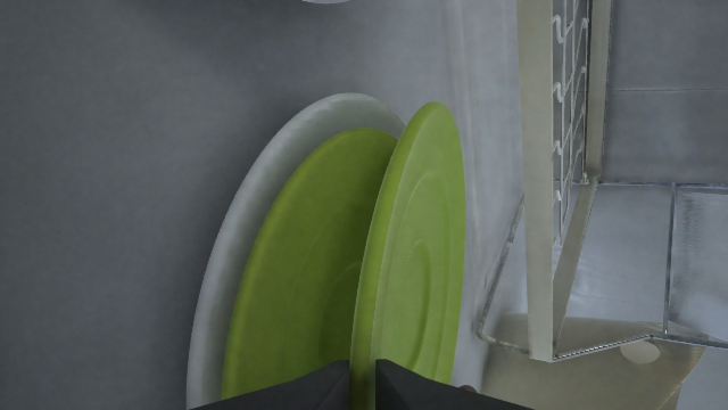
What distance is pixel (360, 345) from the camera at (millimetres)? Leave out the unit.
102
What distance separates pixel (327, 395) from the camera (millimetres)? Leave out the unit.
67
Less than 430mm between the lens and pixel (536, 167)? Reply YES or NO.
YES.
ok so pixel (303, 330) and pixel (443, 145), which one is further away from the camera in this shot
pixel (443, 145)
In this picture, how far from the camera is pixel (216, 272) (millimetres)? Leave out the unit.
106
